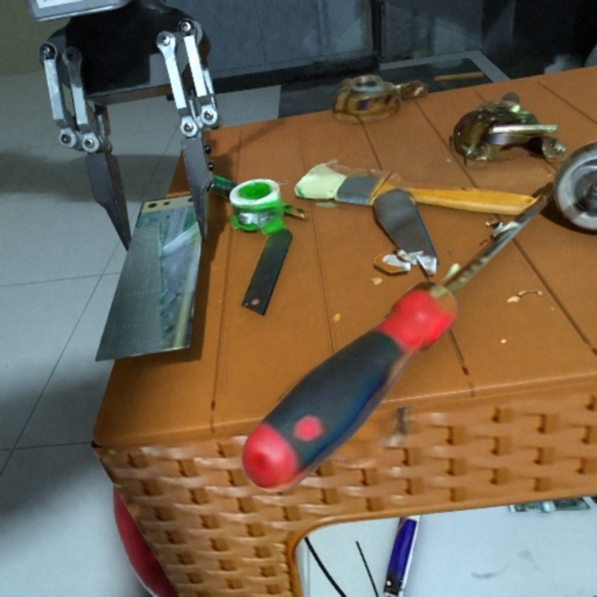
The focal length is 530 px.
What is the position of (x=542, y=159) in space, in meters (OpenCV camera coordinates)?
(0.191, -0.109, 0.411)

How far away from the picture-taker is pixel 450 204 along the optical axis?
36.6cm

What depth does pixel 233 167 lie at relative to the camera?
484mm

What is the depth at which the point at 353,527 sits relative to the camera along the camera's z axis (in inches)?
23.14

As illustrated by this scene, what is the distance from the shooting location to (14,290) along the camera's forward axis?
1081 mm

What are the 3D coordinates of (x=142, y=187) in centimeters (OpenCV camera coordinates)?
(-41.6, -29.8, 140.5)

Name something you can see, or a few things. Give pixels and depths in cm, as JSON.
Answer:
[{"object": "dark flat strip", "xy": [280, 243], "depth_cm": 36.3}, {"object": "flat rectangular plate", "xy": [153, 262], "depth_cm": 30.3}, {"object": "metal fitting", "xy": [507, 121], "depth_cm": 41.2}]

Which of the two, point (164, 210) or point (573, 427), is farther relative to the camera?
point (164, 210)

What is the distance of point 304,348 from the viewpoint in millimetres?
282

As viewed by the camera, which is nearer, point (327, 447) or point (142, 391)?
point (327, 447)

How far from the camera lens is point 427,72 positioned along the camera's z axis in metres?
1.829

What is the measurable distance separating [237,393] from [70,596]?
0.467 metres

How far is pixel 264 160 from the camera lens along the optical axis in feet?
1.594

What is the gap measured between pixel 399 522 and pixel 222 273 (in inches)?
14.98

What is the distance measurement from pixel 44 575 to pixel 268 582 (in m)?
0.392

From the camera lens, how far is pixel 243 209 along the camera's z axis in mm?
375

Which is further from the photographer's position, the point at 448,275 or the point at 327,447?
the point at 448,275

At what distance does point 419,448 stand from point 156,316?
0.149 metres
